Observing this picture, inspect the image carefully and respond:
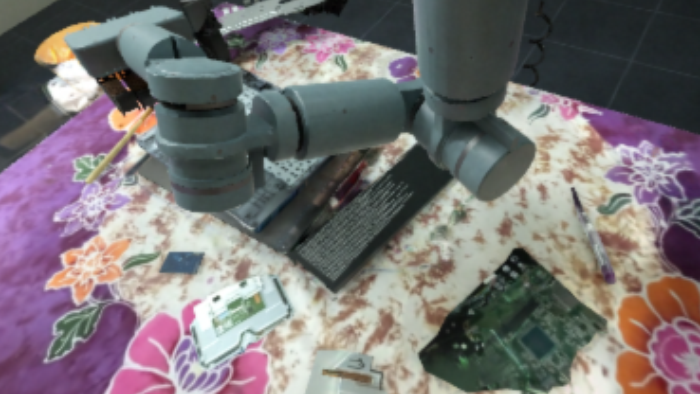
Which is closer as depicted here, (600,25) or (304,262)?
(304,262)

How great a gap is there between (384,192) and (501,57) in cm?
28.4

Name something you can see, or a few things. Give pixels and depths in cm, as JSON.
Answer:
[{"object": "black laptop battery", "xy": [410, 180], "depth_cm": 54.2}, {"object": "green motherboard", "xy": [515, 341], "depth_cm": 40.1}, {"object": "silver touchpad bracket", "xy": [247, 298], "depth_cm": 49.4}, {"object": "silver metal plate", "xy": [357, 376], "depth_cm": 41.3}]

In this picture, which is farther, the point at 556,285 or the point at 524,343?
the point at 556,285

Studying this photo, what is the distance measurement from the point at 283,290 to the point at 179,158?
252mm

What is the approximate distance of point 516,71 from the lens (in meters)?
1.747

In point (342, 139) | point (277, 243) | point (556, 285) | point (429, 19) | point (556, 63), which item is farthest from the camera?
point (556, 63)

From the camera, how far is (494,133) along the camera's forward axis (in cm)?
33.5

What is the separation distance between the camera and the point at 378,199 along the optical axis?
532 mm

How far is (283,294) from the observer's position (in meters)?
0.488

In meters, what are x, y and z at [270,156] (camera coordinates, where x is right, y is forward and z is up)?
(-0.067, 0.340, 0.035)

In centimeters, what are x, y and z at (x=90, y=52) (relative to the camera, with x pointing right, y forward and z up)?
(-23.9, 38.6, 13.4)

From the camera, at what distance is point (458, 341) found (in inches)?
16.26

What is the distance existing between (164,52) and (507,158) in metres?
0.291

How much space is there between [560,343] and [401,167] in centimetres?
30.0

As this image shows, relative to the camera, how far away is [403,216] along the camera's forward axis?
509 mm

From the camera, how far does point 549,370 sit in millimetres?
379

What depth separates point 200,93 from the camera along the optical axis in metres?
0.271
